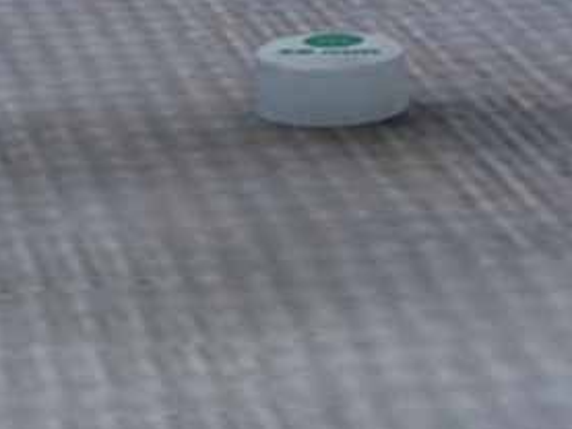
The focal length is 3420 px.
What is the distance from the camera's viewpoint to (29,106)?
2.302ft

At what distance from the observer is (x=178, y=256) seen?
596 mm

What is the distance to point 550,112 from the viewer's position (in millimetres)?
682

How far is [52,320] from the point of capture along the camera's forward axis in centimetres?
56.4

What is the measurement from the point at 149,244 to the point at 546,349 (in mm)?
92

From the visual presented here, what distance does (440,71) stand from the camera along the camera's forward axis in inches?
28.26

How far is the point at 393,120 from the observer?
680mm

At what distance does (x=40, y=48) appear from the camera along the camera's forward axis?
0.751 meters

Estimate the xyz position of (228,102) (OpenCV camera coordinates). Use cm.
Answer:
(-1.2, -2.3, 69.9)

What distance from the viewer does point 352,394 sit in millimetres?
524

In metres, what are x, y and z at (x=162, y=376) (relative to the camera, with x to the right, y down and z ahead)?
(-0.019, 0.025, 0.535)

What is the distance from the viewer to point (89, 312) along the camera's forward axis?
56.8 centimetres

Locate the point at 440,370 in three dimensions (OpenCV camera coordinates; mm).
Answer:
(24, 24, 533)
